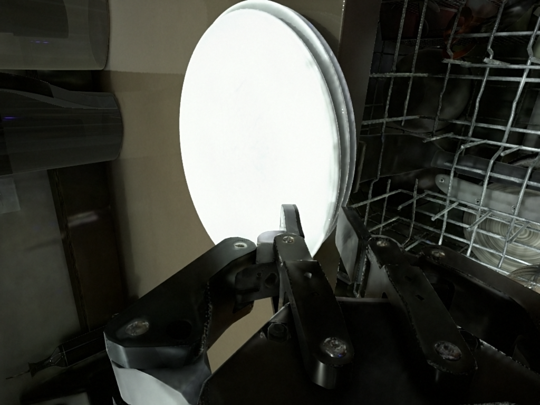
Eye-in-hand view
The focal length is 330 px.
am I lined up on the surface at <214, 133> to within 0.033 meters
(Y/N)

N

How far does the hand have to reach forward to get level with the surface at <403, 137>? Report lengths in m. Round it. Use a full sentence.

Ignoring sideways offset, the surface at <403, 137> is ahead of the fingertips along the approach axis by 0.32 meters.

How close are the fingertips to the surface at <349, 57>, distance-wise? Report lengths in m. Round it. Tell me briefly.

The surface at <349, 57> sits 0.12 meters from the gripper's fingertips.

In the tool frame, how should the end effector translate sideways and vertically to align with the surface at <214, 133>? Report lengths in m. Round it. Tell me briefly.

Move the gripper 0.07 meters left and 0.02 meters up.

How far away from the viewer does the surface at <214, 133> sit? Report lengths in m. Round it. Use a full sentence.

From the viewpoint of this photo, the surface at <214, 133> is 0.30 meters away.

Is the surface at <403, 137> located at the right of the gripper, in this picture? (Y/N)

Y

